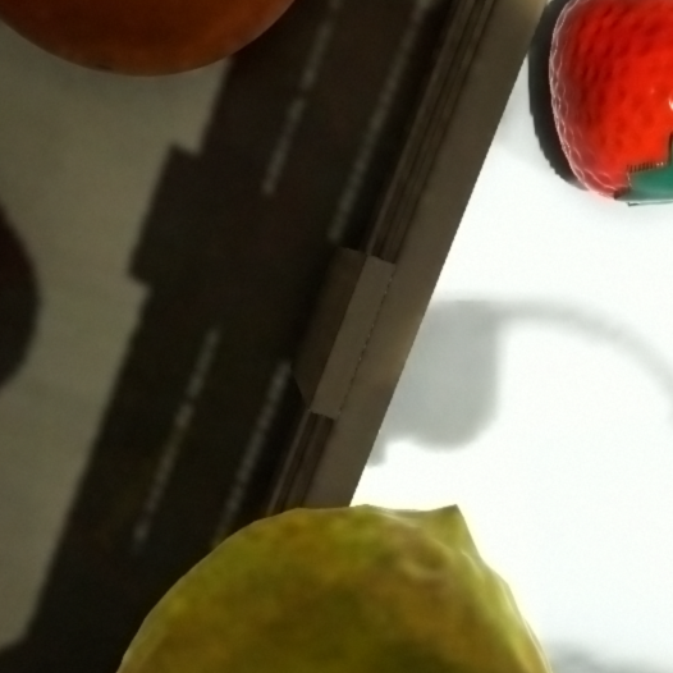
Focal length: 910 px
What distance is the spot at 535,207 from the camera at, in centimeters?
about 22.0cm
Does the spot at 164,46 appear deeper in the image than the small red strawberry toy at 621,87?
nope
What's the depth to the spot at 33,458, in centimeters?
about 20.9cm
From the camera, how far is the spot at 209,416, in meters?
about 0.212m
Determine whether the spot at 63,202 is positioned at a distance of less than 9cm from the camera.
nope
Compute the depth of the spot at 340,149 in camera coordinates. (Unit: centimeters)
about 20.8cm
